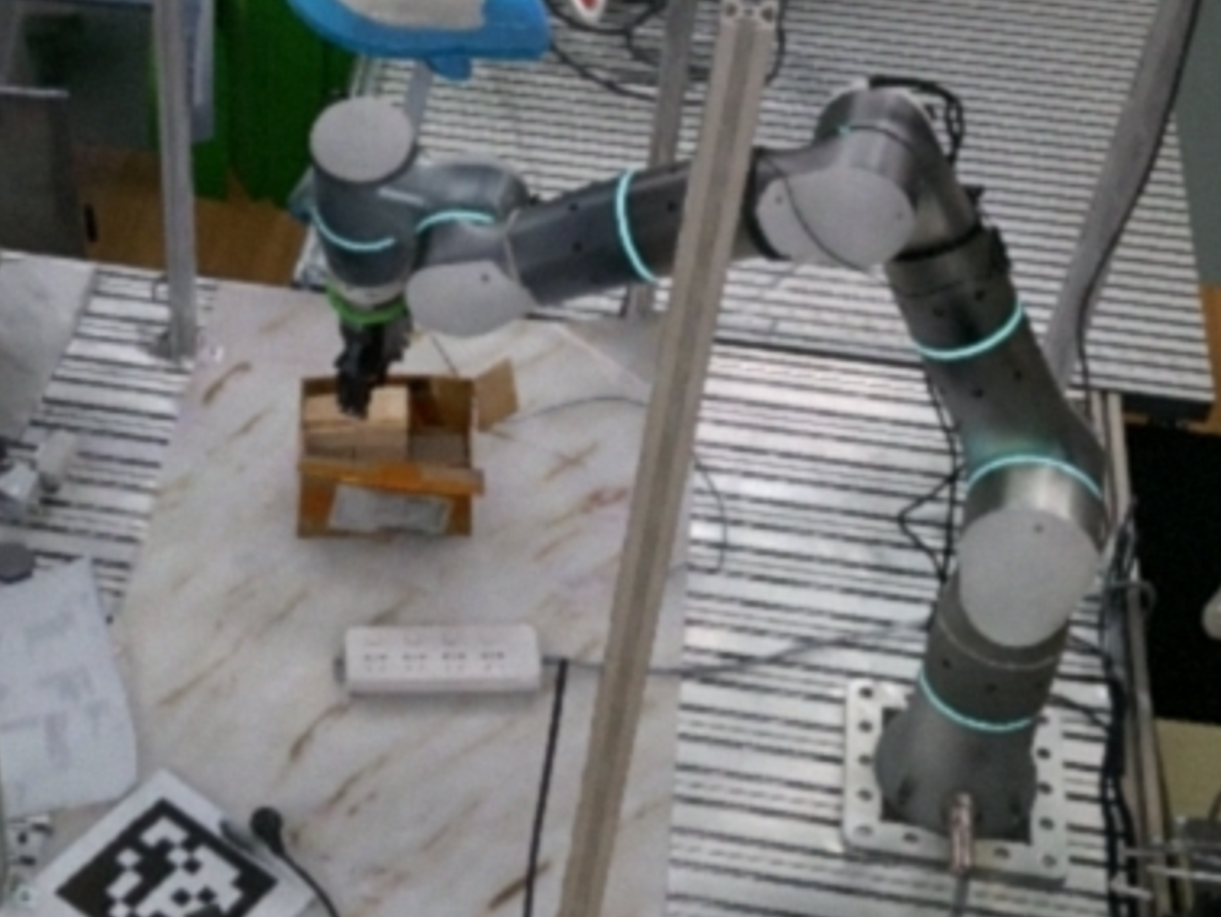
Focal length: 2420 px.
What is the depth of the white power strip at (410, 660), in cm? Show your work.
Real size ~ 21.9 cm
Edges: (332, 660), (538, 660)
Size in the image = 538 - 332 = 206 px
Depth = focal length * real size / size in the image = 2420 * 21.9 / 206 = 257.3 cm
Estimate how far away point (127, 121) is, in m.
4.526
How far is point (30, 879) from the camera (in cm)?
236.1
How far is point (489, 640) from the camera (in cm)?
257.0
